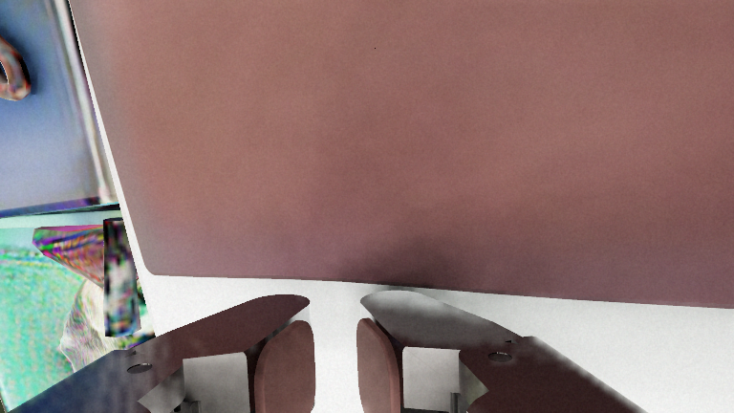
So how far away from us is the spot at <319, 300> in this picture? Somewhere near 0.181 m.
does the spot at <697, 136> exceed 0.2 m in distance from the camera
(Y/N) N.
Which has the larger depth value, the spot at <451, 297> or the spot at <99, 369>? The spot at <451, 297>, by depth.
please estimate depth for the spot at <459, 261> It's about 0.146 m away.
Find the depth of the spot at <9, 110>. That's 0.233 m.
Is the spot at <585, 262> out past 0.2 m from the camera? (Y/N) N.
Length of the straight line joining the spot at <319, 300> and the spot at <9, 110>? Straight line: 0.178 m.
